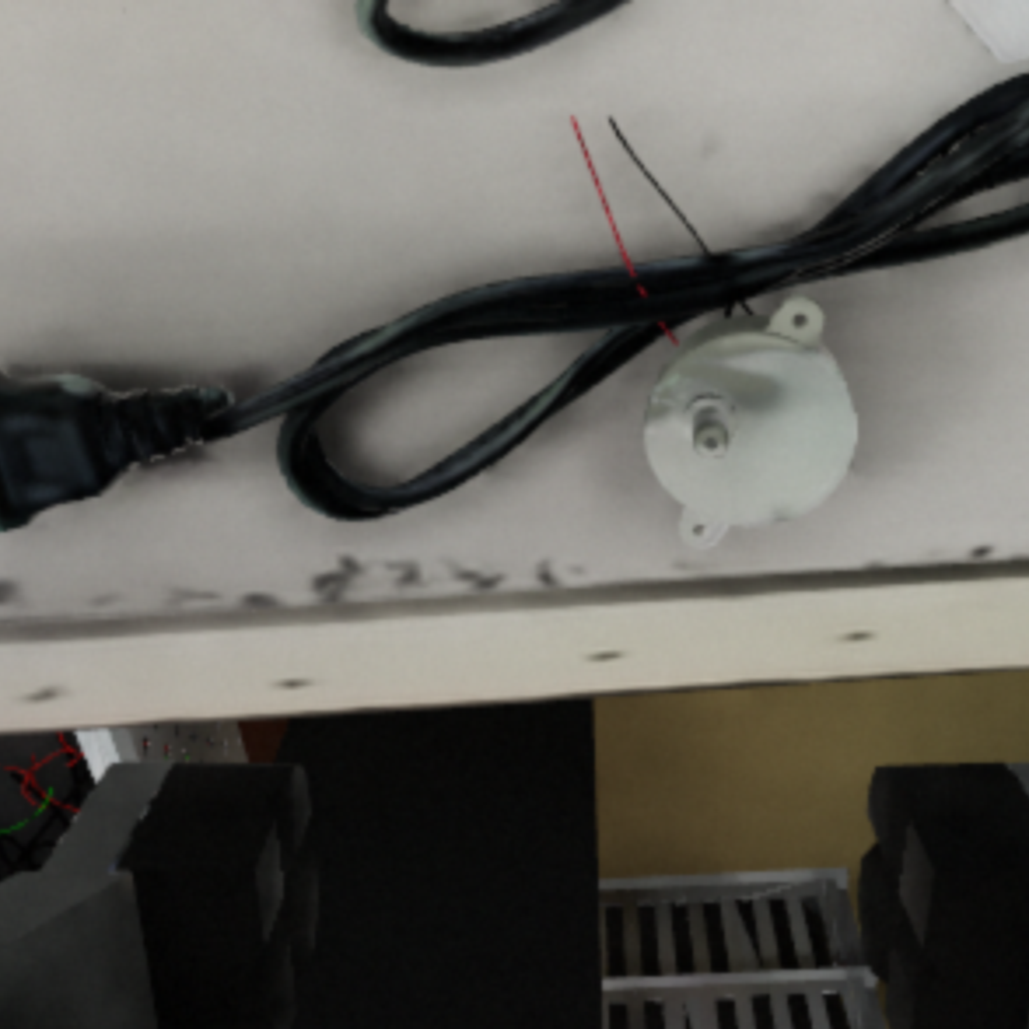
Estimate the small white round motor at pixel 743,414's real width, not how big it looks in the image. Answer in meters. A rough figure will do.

0.03m

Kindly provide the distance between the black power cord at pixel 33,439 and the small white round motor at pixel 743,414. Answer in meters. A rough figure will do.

0.12m

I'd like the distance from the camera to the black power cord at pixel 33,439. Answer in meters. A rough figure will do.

0.22m

